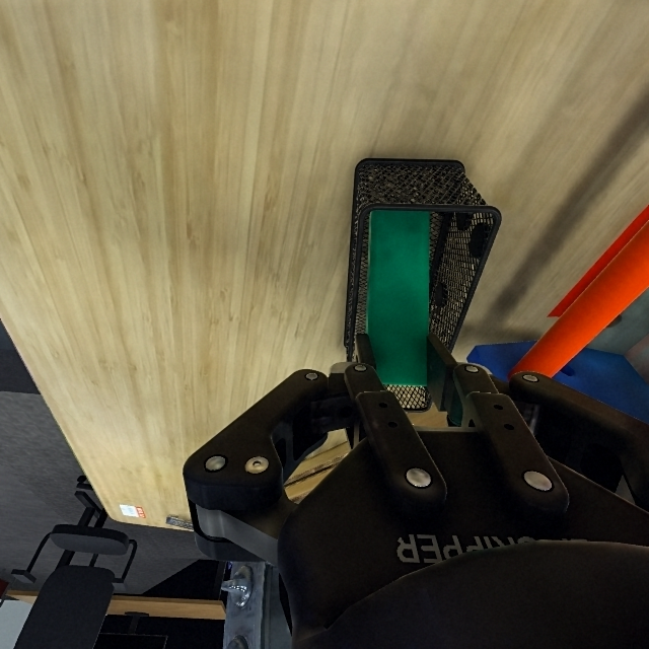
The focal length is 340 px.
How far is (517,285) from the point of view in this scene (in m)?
0.234

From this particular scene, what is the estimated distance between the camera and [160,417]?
0.369 metres

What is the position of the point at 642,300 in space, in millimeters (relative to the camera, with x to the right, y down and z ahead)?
(214, -16, 227)

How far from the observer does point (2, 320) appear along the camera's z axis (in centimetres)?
27.9

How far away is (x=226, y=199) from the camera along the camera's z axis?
0.201 meters

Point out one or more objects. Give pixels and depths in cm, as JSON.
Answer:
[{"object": "black mesh container", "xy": [478, 235], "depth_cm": 15.8}]

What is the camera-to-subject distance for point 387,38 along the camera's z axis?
0.149 meters

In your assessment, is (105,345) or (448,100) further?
(105,345)

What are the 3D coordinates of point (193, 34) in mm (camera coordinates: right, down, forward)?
(-59, -130, 151)

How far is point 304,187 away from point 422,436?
15.4 centimetres

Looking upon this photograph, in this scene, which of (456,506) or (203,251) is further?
(203,251)

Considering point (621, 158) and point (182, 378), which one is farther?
point (182, 378)

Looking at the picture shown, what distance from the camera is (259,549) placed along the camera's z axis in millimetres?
77

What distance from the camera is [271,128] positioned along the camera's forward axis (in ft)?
0.574

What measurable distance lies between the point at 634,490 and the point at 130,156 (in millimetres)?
251

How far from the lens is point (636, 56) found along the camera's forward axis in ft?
0.491

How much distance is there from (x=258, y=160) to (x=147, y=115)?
0.058 meters

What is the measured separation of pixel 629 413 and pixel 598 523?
0.201m
